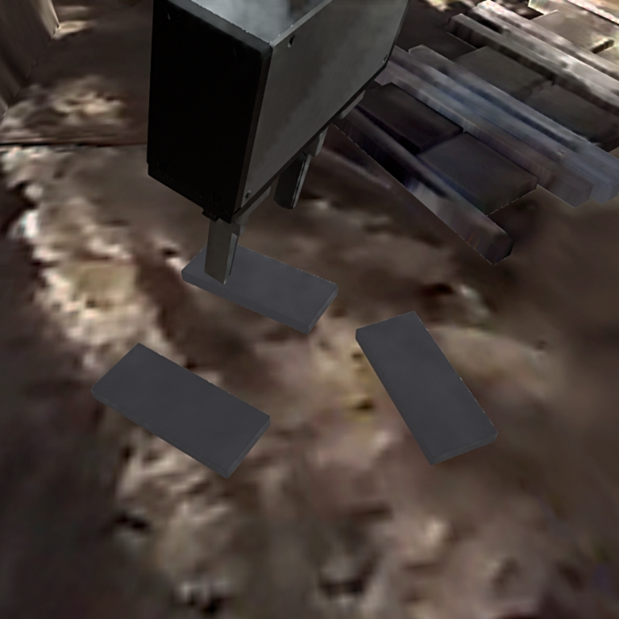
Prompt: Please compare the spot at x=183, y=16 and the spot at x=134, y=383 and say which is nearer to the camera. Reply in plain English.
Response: I'd say the spot at x=183, y=16.

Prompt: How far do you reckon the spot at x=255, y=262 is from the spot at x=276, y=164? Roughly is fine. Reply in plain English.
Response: About 14 cm.

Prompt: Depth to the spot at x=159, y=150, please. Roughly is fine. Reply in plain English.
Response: Roughly 28 cm.

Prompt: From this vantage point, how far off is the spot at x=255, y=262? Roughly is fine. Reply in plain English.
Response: Depth: 43 cm.

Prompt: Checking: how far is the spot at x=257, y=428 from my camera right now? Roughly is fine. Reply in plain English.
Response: Looks like 35 cm.

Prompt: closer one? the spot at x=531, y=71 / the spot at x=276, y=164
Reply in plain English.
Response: The spot at x=276, y=164 is the nearer one.

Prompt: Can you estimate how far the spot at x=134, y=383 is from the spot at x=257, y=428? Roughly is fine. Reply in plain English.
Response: About 7 cm, straight-line.

